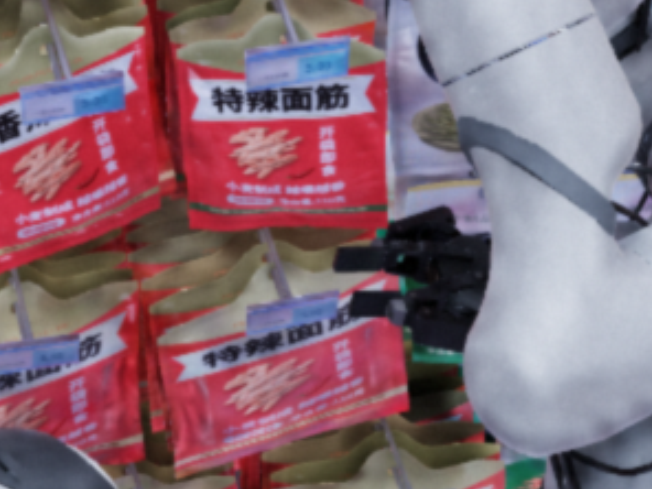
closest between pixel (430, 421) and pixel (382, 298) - pixel (382, 298)
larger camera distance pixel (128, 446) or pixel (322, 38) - pixel (128, 446)
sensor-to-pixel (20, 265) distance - 2.6 metres
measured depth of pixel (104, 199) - 2.5 metres
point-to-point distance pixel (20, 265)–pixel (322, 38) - 0.4 metres
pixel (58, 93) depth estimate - 2.3 metres
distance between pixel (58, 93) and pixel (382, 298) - 0.3 metres
